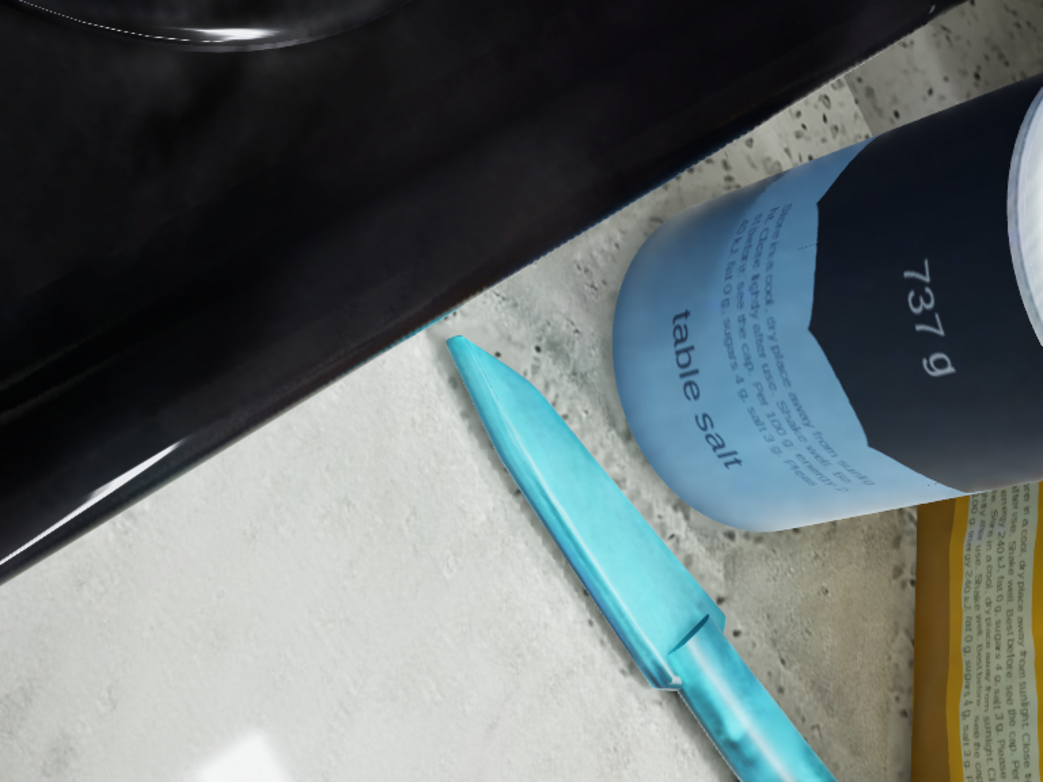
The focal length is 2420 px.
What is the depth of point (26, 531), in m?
0.44
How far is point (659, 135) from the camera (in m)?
0.54
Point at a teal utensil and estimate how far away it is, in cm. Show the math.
Location: (774, 741)
Edges: (713, 743), (772, 697)
Size in the image = sqrt((772 - 713)^2 + (743 - 697)^2) = 75 px
Actual size ≈ 1.8 cm
Distance from the camera = focal length * actual size / size in the image = 2420 * 1.8 / 75 = 58.1 cm
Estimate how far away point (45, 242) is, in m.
0.46
